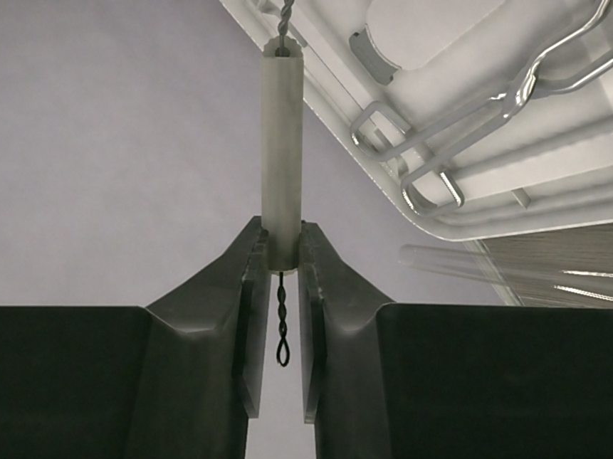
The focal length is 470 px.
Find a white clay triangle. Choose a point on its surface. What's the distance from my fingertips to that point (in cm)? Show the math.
Where the fingertips would meet: at (283, 213), depth ≈ 14.4 cm
White clay triangle: at (284, 131), depth ≈ 11.8 cm
Ahead = object depth − fingertip depth = 11.8 − 14.4 = -2.6 cm
Right of the fingertips ≈ 0.1 cm
Down from the fingertips ≈ -1.7 cm
Straight-line distance = √(ahead² + right² + down²) = √((-2.6)² + 0.1² + (-1.7)²) = 3.1 cm
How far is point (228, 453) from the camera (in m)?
0.088
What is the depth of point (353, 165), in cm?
35.6
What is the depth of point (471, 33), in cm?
18.5
